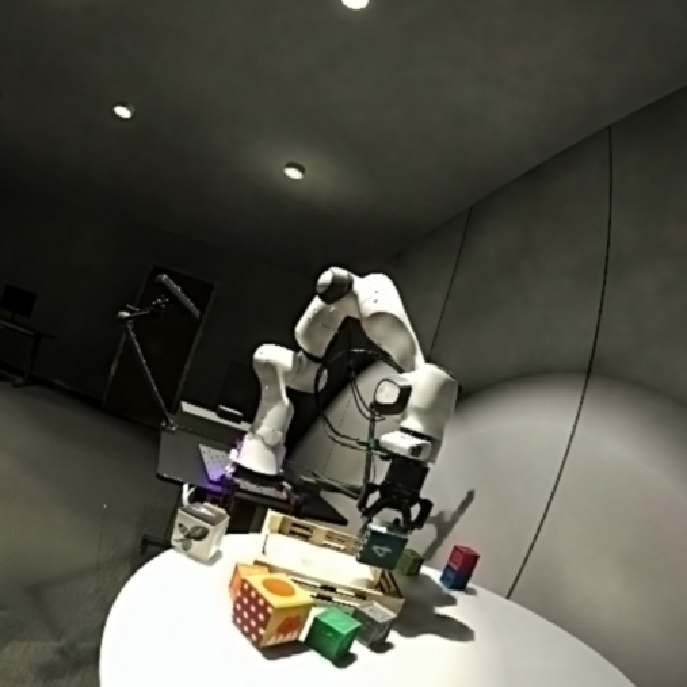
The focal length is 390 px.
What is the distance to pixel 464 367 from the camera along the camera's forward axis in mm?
1875

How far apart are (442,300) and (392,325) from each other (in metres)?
1.596

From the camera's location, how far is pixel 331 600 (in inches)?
22.64

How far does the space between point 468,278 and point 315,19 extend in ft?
5.182

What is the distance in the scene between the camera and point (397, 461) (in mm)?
692

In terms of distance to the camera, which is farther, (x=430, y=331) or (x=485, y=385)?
(x=430, y=331)

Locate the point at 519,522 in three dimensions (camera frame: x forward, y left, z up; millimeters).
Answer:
(1127, -607, -575)

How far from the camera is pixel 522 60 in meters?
1.228

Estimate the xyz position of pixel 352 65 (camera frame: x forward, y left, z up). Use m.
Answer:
(1.598, -0.074, 1.370)

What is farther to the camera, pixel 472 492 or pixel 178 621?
pixel 472 492

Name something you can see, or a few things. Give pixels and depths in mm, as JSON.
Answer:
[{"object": "green block", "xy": [332, 637], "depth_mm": 425}, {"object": "patterned block", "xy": [266, 622], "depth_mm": 398}, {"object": "patterned cube", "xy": [367, 550], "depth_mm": 643}, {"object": "grey block", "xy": [373, 613], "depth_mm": 510}]

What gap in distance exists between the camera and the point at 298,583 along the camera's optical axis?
56.9 centimetres

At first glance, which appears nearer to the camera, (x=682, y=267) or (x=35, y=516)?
(x=682, y=267)

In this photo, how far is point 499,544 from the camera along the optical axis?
45.70 inches

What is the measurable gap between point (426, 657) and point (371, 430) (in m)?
1.190

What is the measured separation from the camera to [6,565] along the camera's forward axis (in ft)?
3.166

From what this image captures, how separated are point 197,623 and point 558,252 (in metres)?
1.722

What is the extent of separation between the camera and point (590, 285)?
4.069 feet
